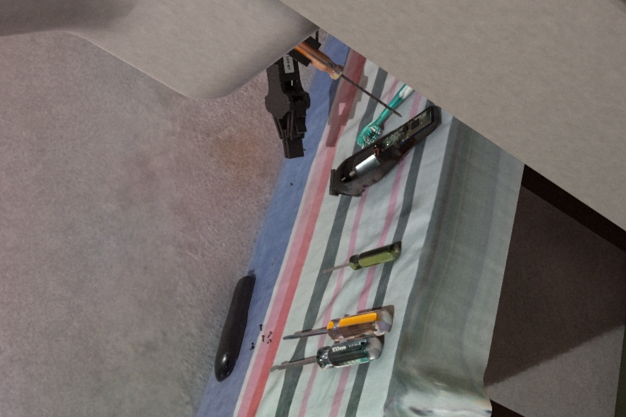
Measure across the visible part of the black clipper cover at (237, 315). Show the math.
Physical size: about 13.6 cm
Endpoints: (220, 384), (247, 275)
Size in pixels = sqrt((247 - 220)^2 + (384 - 275)^2) = 112 px
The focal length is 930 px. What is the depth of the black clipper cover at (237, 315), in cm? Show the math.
Distance from the camera = focal length * physical size / size in pixels = 930 * 13.6 / 112 = 112.9 cm
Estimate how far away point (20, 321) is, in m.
0.985
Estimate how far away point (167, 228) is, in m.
1.114
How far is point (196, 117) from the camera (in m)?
1.179
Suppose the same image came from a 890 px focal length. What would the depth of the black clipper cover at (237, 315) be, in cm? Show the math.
Distance from the camera = focal length * physical size / size in pixels = 890 * 13.6 / 112 = 108.1 cm
